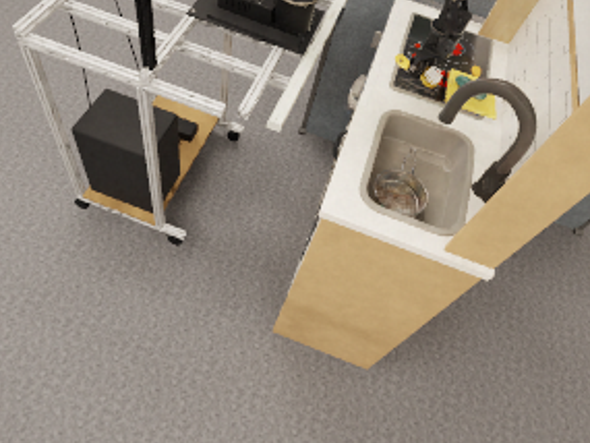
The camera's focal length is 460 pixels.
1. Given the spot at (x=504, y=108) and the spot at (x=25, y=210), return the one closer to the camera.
spot at (x=504, y=108)
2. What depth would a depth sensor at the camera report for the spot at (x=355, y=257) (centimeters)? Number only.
83.6
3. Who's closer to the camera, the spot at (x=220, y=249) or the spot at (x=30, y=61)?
spot at (x=30, y=61)
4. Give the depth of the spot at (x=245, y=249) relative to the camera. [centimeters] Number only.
139.1
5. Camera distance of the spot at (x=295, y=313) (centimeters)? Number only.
113.0
